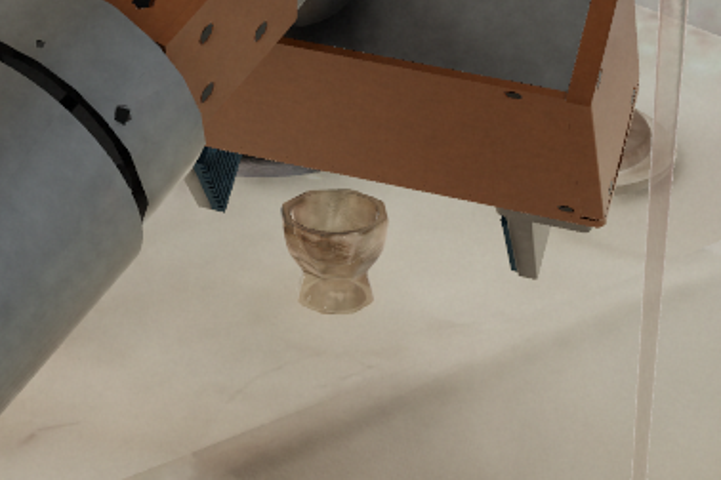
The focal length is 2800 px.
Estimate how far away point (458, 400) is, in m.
0.866
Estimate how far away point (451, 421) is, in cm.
86.3
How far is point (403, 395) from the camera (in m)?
0.861
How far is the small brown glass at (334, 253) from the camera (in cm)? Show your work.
True span ≈ 4.2 cm
Opposite edges: (334, 189), (334, 314)
Span in pixels = 314 − 189 = 125 px
Distance = focal length × true span / span in pixels = 2800 × 4.2 / 125 = 94.1 cm
